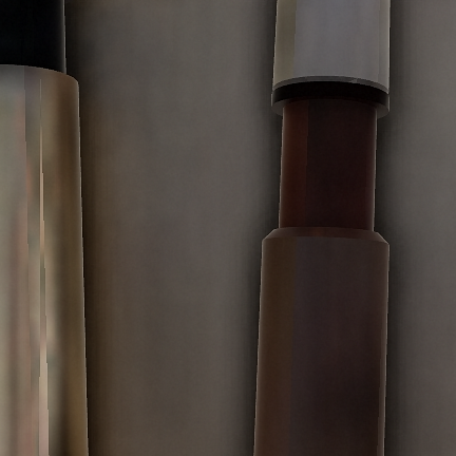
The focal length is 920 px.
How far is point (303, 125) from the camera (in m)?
0.101
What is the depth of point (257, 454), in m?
0.100
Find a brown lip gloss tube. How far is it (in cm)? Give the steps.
Position in the image: (321, 148)
Edges: (261, 267), (388, 271)
Span in the image = sqrt((388 - 261)^2 + (271 - 267)^2) = 127 px
Physical span: about 1.4 cm
Depth = focal length * physical span / span in the image = 920 * 1.4 / 127 = 10.1 cm
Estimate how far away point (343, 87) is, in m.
0.099
